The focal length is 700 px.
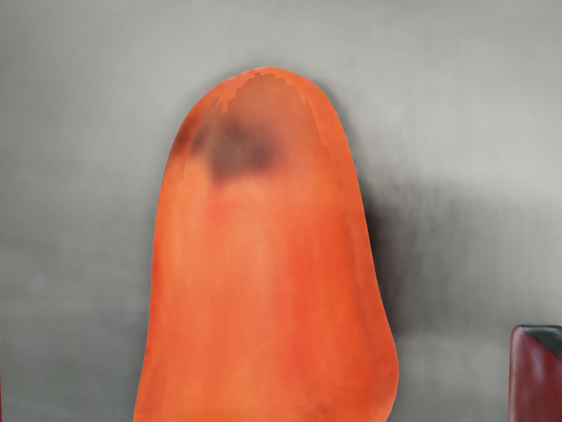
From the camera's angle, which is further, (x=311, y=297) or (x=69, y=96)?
(x=69, y=96)

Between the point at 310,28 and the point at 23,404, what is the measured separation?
0.381 ft

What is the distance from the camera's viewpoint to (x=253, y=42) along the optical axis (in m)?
0.16

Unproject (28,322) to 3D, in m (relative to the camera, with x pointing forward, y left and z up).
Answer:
(0.175, 0.063, -0.028)

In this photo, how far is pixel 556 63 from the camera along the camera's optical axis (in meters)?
0.15

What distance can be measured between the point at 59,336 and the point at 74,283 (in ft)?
0.05

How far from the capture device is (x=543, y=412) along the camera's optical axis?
3.55 inches

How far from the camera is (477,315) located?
0.504 feet

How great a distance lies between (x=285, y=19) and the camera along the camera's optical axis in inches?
6.16

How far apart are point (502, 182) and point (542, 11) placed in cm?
3.7

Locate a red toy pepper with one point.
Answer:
[264,207]

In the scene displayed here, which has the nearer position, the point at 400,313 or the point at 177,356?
the point at 177,356

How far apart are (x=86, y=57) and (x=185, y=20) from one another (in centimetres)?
2.6

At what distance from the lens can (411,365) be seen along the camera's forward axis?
0.517ft

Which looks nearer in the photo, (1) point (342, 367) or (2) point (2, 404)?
(1) point (342, 367)

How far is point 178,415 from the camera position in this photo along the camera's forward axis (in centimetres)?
12.0

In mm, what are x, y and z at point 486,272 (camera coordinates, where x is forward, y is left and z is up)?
(153, -45, -13)

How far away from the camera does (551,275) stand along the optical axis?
0.492 feet
